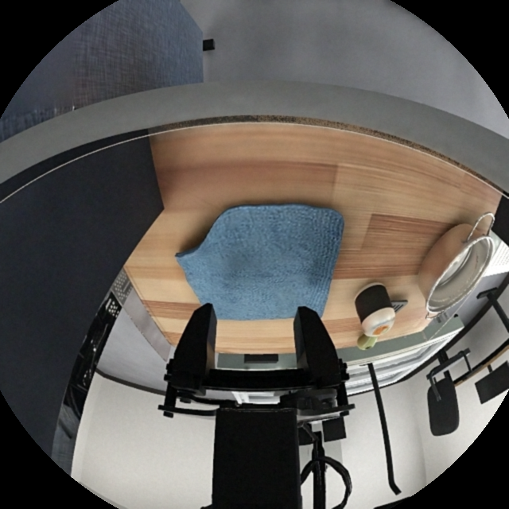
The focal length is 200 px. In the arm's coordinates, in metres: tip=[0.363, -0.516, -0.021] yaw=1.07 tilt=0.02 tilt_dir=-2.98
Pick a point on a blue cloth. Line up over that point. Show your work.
Blue cloth: pixel (254, 254)
Going straight down, the gripper lands at: (256, 286)
Gap right in the picture ≈ -0.001 m
Gap up in the picture ≈ 0.030 m
Picture right, in the arm's axes = (cos(yaw), sin(yaw)) = (cos(1.07), sin(1.07)) = (0.480, 0.877)
Picture up, in the arm's axes = (-sin(yaw), cos(yaw)) = (-0.877, 0.480)
Move = gap right · picture right + gap up · picture up = -0.001 · (0.480, 0.877) + 0.030 · (-0.877, 0.480) = (-0.027, 0.014) m
Target = tip + move = (0.363, -0.516) + (-0.027, 0.014) = (0.336, -0.502) m
Distance to move = √((-0.027)² + 0.014²) = 0.030 m
Already lined up (within 0.02 m)? 0.030 ≥ 0.02, so no
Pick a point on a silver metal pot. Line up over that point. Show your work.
Silver metal pot: pixel (440, 292)
Going straight down, the gripper lands at: (256, 286)
Gap right in the picture ≈ 0.206 m
Gap up in the picture ≈ -0.017 m
Picture right, in the arm's axes = (cos(yaw), sin(yaw)) = (cos(1.07), sin(1.07)) = (0.480, 0.877)
Picture up, in the arm's axes = (-sin(yaw), cos(yaw)) = (-0.877, 0.480)
Move = gap right · picture right + gap up · picture up = 0.206 · (0.480, 0.877) + (-0.017) · (-0.877, 0.480) = (0.114, 0.173) m
Target = tip + move = (0.363, -0.516) + (0.114, 0.173) = (0.477, -0.343) m
Distance to move = √(0.114² + 0.173²) = 0.207 m
Already lined up (within 0.02 m)? 0.207 ≥ 0.02, so no
